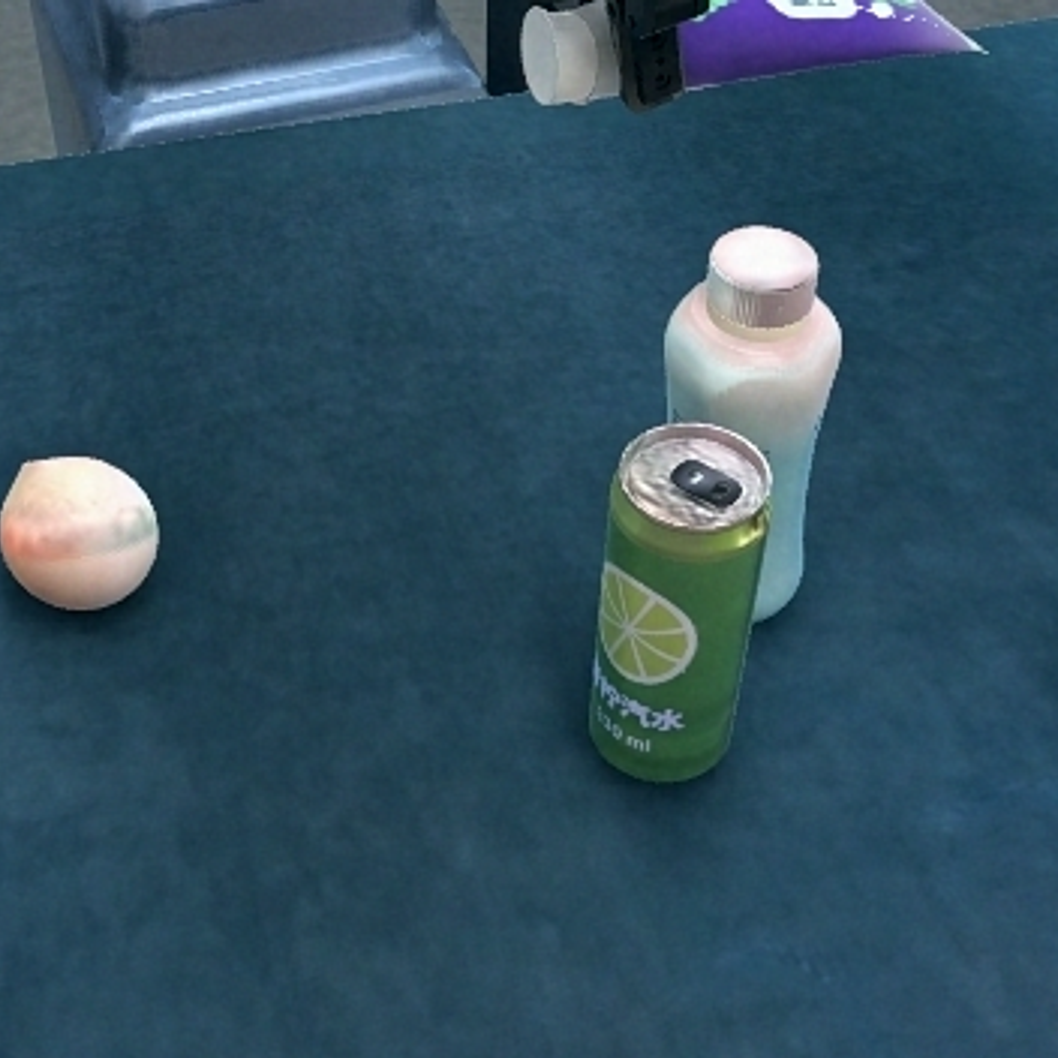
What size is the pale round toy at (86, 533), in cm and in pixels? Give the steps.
Physical size ≈ 6.2 cm
Opposite edges: (0, 533), (158, 533)
Size in the image = 158 - 0 = 158 px
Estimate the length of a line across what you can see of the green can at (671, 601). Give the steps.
Physical size ≈ 5.4 cm
Opposite edges: (601, 595), (754, 609)
Size in the image = sqrt((754 - 601)^2 + (609 - 595)^2) = 154 px
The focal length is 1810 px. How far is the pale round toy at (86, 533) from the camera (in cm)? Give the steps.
Distance = focal length * physical size / size in the image = 1810 * 6.2 / 158 = 71.0 cm
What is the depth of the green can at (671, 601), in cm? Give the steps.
Distance = focal length * physical size / size in the image = 1810 * 5.4 / 154 = 63.5 cm
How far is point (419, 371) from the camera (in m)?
0.874
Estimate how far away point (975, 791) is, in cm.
70.5
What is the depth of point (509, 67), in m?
1.245
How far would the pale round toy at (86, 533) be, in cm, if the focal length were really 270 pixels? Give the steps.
Distance = focal length * physical size / size in the image = 270 * 6.2 / 158 = 10.6 cm
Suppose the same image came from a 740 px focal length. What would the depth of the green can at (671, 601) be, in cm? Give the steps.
Distance = focal length * physical size / size in the image = 740 * 5.4 / 154 = 25.9 cm
